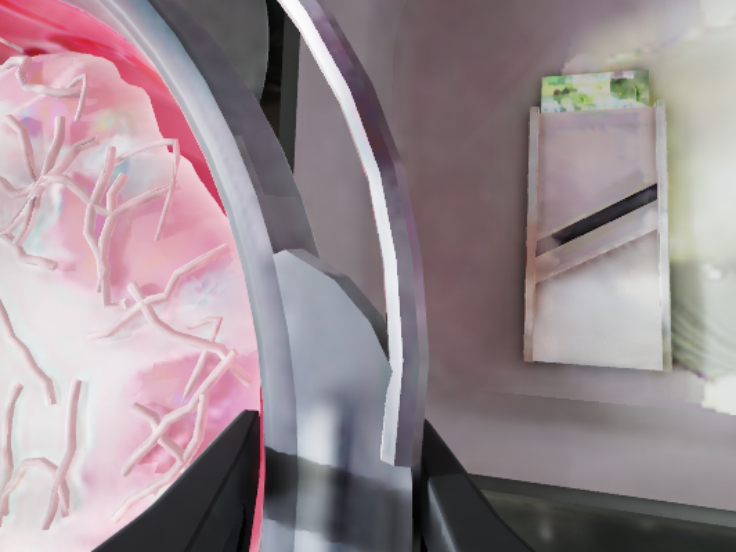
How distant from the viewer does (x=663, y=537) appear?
25.3cm

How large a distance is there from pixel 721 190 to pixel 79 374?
38.8cm

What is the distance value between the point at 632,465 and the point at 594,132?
0.21m

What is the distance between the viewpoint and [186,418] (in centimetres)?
13.3

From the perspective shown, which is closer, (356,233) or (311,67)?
(311,67)

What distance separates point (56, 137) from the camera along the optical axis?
13.8 cm

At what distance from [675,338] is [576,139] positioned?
0.14m

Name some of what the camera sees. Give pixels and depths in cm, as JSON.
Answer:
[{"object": "white mandoline slicer", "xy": [595, 219], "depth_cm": 39.2}]

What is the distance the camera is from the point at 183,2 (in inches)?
9.29

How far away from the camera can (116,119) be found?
5.58 inches

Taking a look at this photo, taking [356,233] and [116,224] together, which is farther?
[356,233]

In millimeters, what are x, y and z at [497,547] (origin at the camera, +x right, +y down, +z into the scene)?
(14, 30, 69)

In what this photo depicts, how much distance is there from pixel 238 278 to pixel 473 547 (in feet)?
0.28

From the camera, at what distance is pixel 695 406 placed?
0.38 meters

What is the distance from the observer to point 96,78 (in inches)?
5.75

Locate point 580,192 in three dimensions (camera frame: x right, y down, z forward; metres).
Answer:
(0.141, -0.057, 0.396)

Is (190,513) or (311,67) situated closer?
(190,513)

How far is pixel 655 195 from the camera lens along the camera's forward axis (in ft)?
1.25
